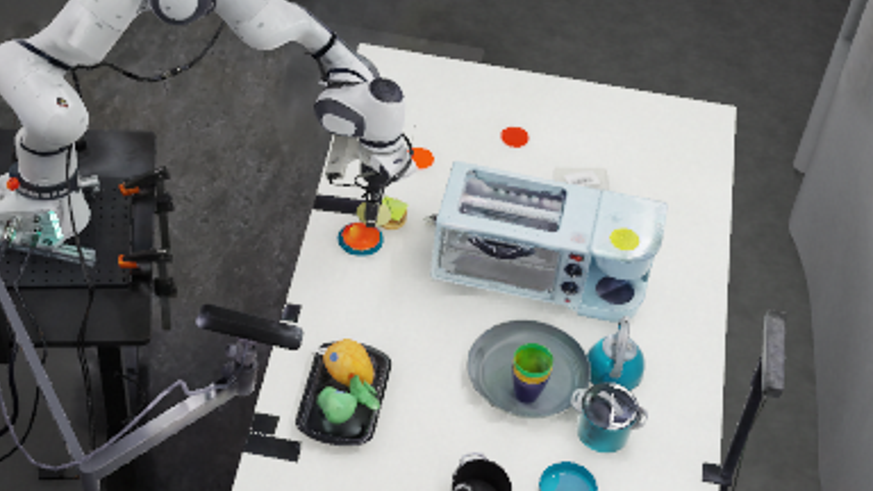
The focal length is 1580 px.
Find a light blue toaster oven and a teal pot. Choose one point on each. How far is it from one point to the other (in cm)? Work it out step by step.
Light blue toaster oven: pixel (605, 264), depth ≈ 319.8 cm
Teal pot: pixel (608, 439), depth ≈ 305.9 cm
Difference across the image ≈ 34.6 cm
Depth difference = 319.8 - 305.9 = 13.9 cm
Distance = sqrt(difference across the image^2 + depth difference^2) = sqrt(34.6^2 + 13.9^2) = 37.3 cm
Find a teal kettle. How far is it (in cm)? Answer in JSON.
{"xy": [605, 367], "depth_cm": 316.6}
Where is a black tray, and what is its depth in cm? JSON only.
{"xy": [362, 423], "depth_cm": 307.4}
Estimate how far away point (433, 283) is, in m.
3.331
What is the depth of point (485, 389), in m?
3.160
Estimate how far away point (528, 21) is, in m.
5.127
